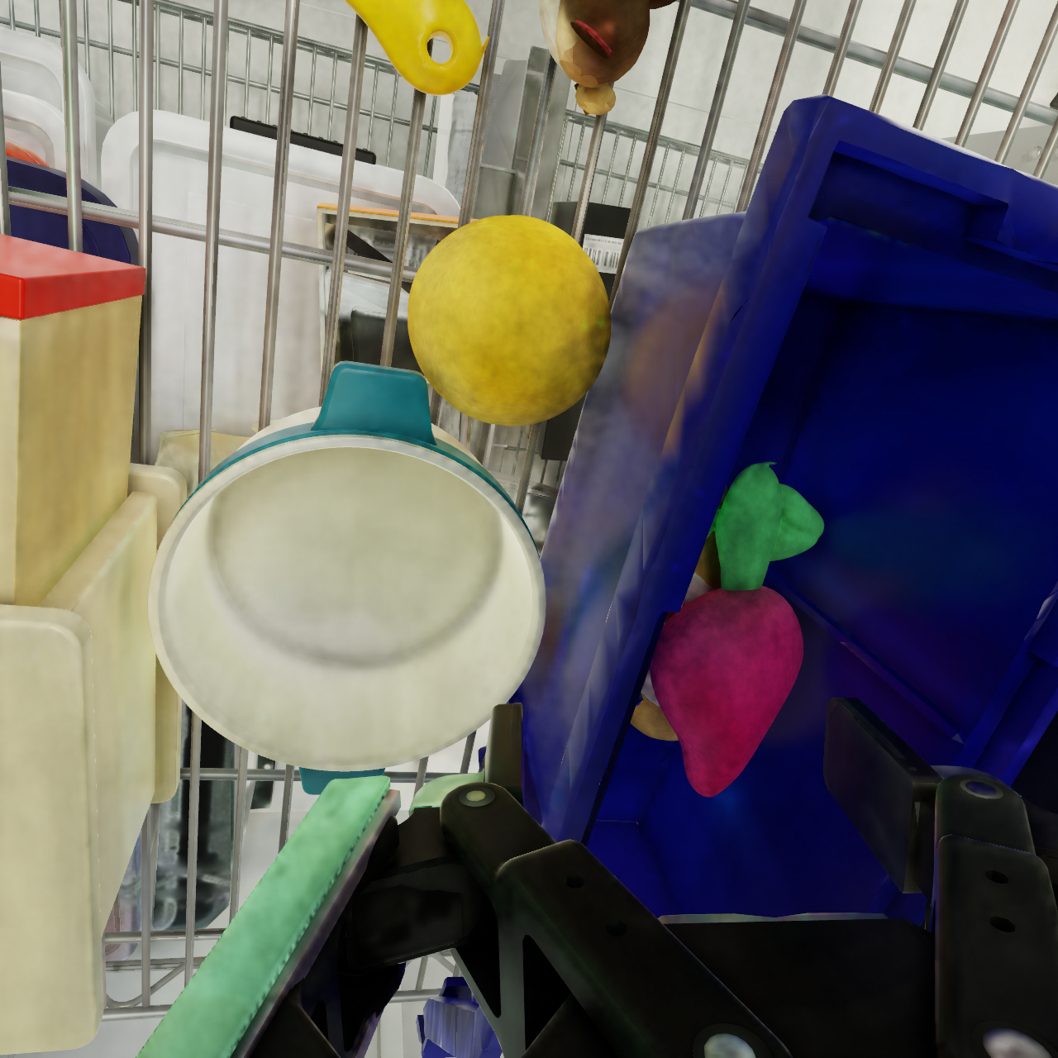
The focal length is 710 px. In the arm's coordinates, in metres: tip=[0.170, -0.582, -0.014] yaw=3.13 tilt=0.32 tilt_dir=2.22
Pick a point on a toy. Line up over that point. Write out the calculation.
Toy: pixel (411, 37)
Going straight down, the gripper lands at: (641, 680)
Gap right in the picture ≈ -0.039 m
Gap up in the picture ≈ 0.156 m
Picture right, in the arm's axes = (cos(yaw), sin(yaw)) = (cos(3.13), sin(3.13)) = (-1.000, 0.012)
Picture up, in the arm's axes = (-sin(yaw), cos(yaw)) = (-0.012, -1.000)
Move = gap right · picture right + gap up · picture up = -0.039 · (-1.000, 0.012) + 0.156 · (-0.012, -1.000) = (0.037, -0.156) m
New position = tip + move = (0.170, -0.582) + (0.037, -0.156) = (0.207, -0.738) m
Distance to move = √(0.037² + (-0.156)²) = 0.160 m
Lined up already (within 0.02 m)? 0.160 ≥ 0.02, so no
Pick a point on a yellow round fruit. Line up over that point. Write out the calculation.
Yellow round fruit: pixel (529, 316)
Going straight down, the gripper lands at: (641, 680)
Gap right in the picture ≈ -0.014 m
Gap up in the picture ≈ 0.082 m
Picture right, in the arm's axes = (cos(yaw), sin(yaw)) = (cos(3.13), sin(3.13)) = (-1.000, 0.012)
Picture up, in the arm's axes = (-sin(yaw), cos(yaw)) = (-0.012, -1.000)
Move = gap right · picture right + gap up · picture up = -0.014 · (-1.000, 0.012) + 0.082 · (-0.012, -1.000) = (0.013, -0.082) m
New position = tip + move = (0.170, -0.582) + (0.013, -0.082) = (0.183, -0.664) m
Distance to move = √(0.013² + (-0.082)²) = 0.083 m
Lined up already (within 0.02 m)? 0.083 ≥ 0.02, so no
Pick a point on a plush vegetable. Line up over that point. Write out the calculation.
Plush vegetable: pixel (742, 658)
Going straight down, the gripper lands at: (641, 680)
Gap right in the picture ≈ 0.050 m
Gap up in the picture ≈ -0.027 m (as if seen from straight overhead; perspective puts the point's pixel above the landing spot)
Picture right, in the arm's axes = (cos(yaw), sin(yaw)) = (cos(3.13), sin(3.13)) = (-1.000, 0.012)
Picture up, in the arm's axes = (-sin(yaw), cos(yaw)) = (-0.012, -1.000)
Move = gap right · picture right + gap up · picture up = 0.050 · (-1.000, 0.012) + (-0.027) · (-0.012, -1.000) = (-0.050, 0.028) m
New position = tip + move = (0.170, -0.582) + (-0.050, 0.028) = (0.120, -0.554) m
Distance to move = √((-0.050)² + 0.028²) = 0.057 m
Lined up already (within 0.02 m)? 0.057 ≥ 0.02, so no
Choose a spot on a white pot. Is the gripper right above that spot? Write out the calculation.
White pot: pixel (338, 534)
Going straight down, the gripper lands at: (641, 680)
Gap right in the picture ≈ -0.081 m
Gap up in the picture ≈ -0.005 m (as if seen from straight overhead; perspective puts the point's pixel above the landing spot)
Picture right, in the arm's axes = (cos(yaw), sin(yaw)) = (cos(3.13), sin(3.13)) = (-1.000, 0.012)
Picture up, in the arm's axes = (-sin(yaw), cos(yaw)) = (-0.012, -1.000)
Move = gap right · picture right + gap up · picture up = -0.081 · (-1.000, 0.012) + (-0.005) · (-0.012, -1.000) = (0.081, 0.004) m
New position = tip + move = (0.170, -0.582) + (0.081, 0.004) = (0.251, -0.578) m
Distance to move = √(0.081² + 0.004²) = 0.081 m
Lined up (within 0.02 m)? 0.081 ≥ 0.02, so no
